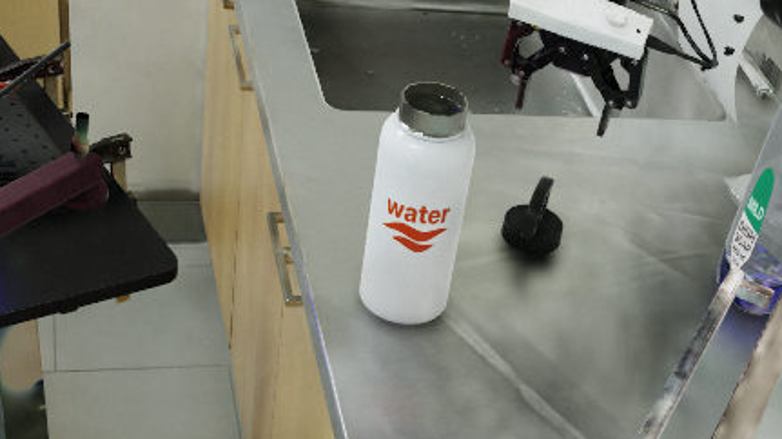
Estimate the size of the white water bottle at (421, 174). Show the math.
True size ≈ 24.3 cm
Endpoints: (394, 322), (439, 83)
Size in the image = sqrt((439 - 394)^2 + (322 - 83)^2) = 243 px
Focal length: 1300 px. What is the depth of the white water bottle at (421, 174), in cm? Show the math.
Distance from the camera = focal length * true size / size in the image = 1300 * 24.3 / 243 = 130.0 cm
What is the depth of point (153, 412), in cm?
233.9
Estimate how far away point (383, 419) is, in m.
1.215
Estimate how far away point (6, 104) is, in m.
1.646
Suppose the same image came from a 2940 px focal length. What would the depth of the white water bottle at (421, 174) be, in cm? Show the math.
Distance from the camera = focal length * true size / size in the image = 2940 * 24.3 / 243 = 294.0 cm
